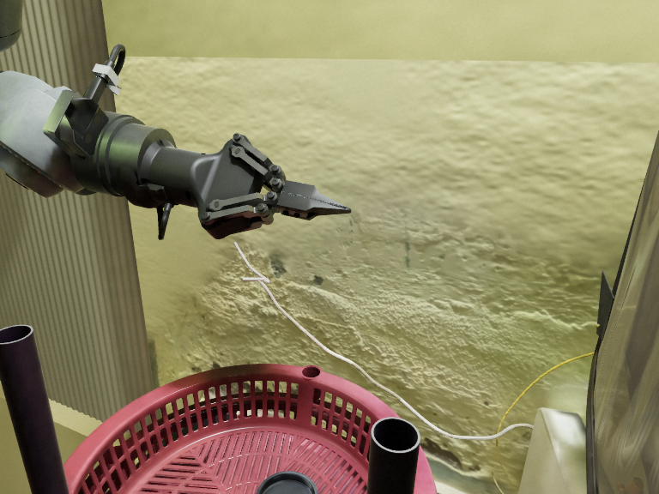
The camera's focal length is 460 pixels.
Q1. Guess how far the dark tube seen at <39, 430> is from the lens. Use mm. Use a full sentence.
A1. By my estimate, the dark tube seen at <39, 430> is 317 millimetres from the camera.

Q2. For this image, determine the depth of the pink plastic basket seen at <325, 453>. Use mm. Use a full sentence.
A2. Seen from the camera, the pink plastic basket seen at <325, 453> lies at a depth of 479 millimetres.

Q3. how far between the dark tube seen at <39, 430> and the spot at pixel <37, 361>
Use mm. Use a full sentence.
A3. Measured point to point, the dark tube seen at <39, 430> and the spot at pixel <37, 361> are 51 millimetres apart.

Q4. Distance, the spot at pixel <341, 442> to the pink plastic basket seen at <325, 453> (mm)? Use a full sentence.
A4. The Euclidean distance from the spot at pixel <341, 442> to the pink plastic basket seen at <325, 453> measures 19 millimetres.

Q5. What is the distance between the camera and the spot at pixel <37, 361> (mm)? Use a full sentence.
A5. The distance from the camera to the spot at pixel <37, 361> comes out to 307 millimetres.

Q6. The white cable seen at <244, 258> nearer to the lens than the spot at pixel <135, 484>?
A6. Nope.

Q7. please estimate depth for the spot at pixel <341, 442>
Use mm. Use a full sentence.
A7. The camera sees the spot at pixel <341, 442> at a depth of 484 millimetres.

